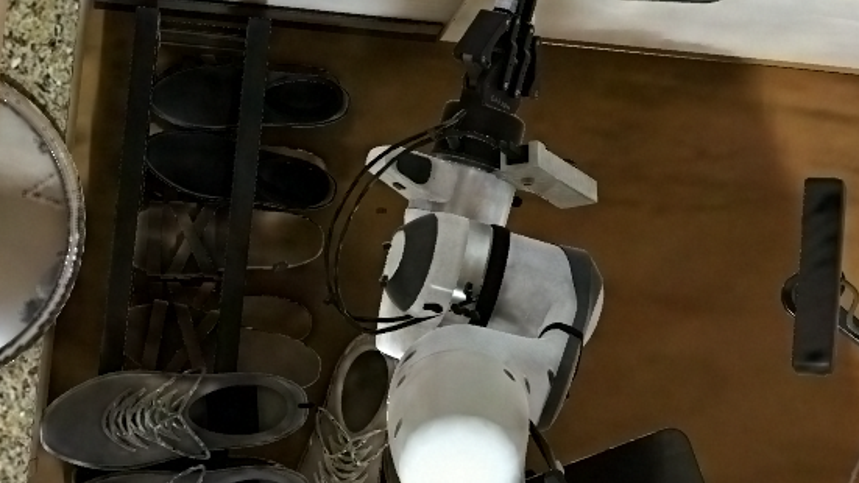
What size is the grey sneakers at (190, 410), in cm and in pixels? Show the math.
Physical span ≈ 29.4 cm
Opposite edges: (39, 432), (305, 395)
Span in the image = √((305 - 39)² + (432 - 395)²) = 269 px
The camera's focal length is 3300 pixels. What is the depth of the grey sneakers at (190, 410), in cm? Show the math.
Distance from the camera = focal length · physical span / span in the image = 3300 · 29.4 / 269 = 360.7 cm
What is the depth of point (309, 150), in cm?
402.8
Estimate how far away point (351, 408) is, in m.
3.972
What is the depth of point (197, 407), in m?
3.631
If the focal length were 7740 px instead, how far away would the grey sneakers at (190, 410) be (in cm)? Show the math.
Distance from the camera = focal length · physical span / span in the image = 7740 · 29.4 / 269 = 845.9 cm
